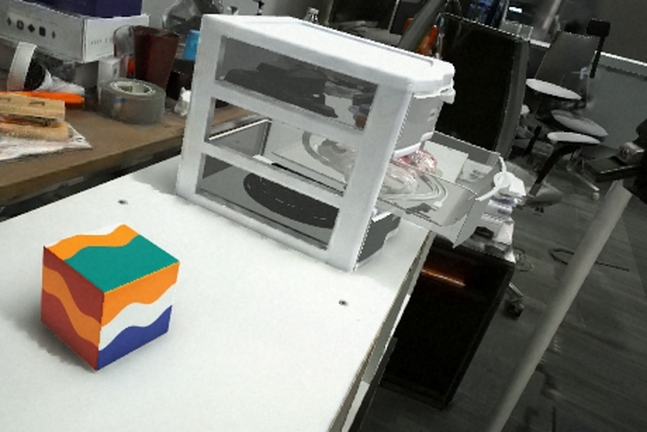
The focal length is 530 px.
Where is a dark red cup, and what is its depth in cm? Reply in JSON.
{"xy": [151, 54], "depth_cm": 98.5}
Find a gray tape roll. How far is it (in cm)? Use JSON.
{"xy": [118, 96], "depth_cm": 88.9}
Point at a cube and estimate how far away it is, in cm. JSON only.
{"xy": [110, 280], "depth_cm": 29.1}
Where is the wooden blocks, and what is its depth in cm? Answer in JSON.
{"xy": [10, 104], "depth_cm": 74.0}
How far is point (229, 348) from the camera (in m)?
0.349
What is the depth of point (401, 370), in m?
1.609
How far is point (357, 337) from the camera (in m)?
0.391
